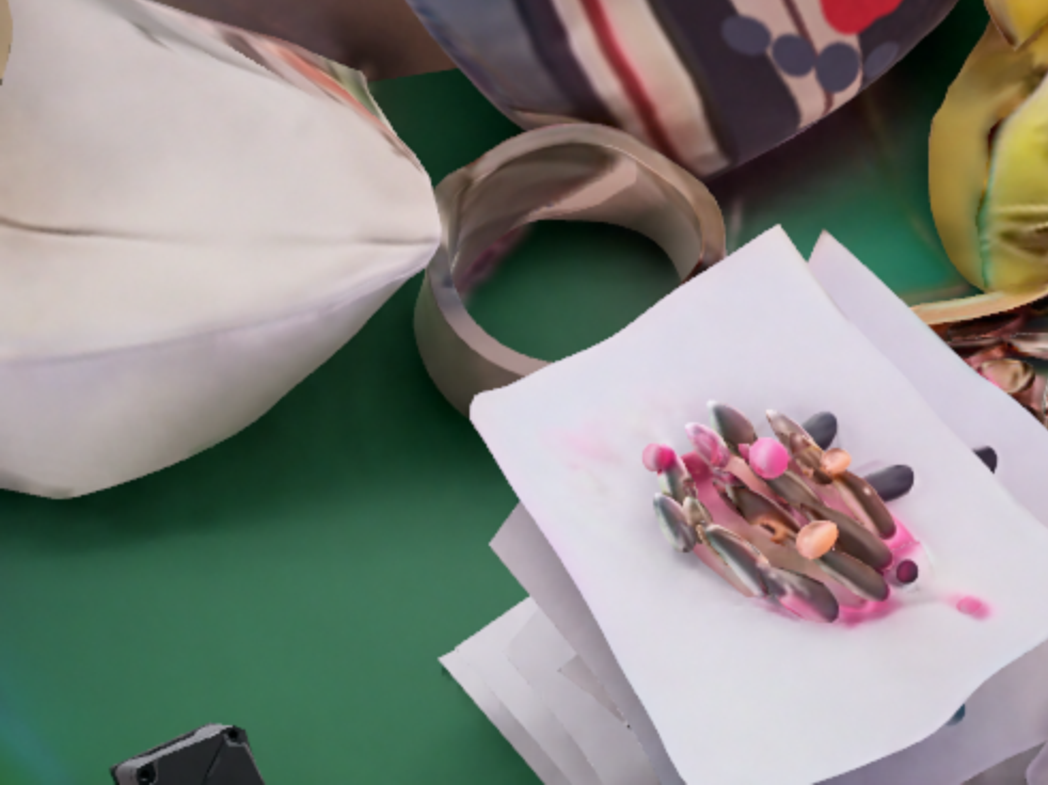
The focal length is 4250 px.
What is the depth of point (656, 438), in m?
1.138
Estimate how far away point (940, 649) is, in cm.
110.5
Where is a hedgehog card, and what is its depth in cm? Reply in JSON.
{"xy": [735, 596], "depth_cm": 110.9}
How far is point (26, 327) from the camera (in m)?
1.219
